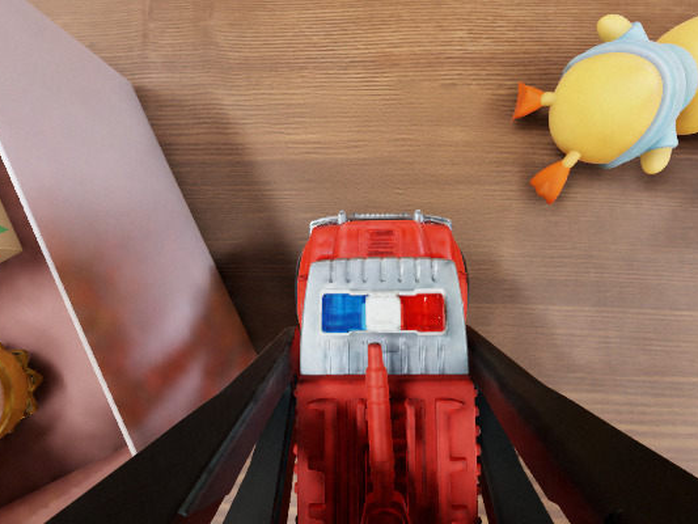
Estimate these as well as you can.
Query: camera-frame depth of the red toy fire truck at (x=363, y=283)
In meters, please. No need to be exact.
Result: 0.08
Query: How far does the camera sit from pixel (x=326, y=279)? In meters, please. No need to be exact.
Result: 0.08
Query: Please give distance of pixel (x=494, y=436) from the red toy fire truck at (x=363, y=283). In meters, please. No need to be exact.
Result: 0.05
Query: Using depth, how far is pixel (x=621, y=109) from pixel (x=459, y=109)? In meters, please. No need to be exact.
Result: 0.08
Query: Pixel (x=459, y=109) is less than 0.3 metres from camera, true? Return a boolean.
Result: True
